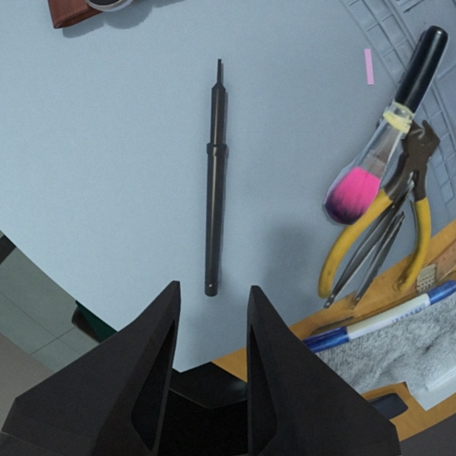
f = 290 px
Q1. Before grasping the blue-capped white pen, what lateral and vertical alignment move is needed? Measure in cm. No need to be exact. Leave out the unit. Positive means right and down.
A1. [+8, +10]

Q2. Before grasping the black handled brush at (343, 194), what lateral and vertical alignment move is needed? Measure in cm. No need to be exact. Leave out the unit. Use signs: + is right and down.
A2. [+6, -3]

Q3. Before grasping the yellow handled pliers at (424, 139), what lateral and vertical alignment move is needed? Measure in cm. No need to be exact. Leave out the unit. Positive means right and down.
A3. [+11, -6]

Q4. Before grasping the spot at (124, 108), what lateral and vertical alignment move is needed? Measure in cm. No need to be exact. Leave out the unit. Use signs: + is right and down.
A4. [-5, -6]

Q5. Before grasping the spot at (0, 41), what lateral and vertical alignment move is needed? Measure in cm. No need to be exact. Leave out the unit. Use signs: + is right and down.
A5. [-13, -11]

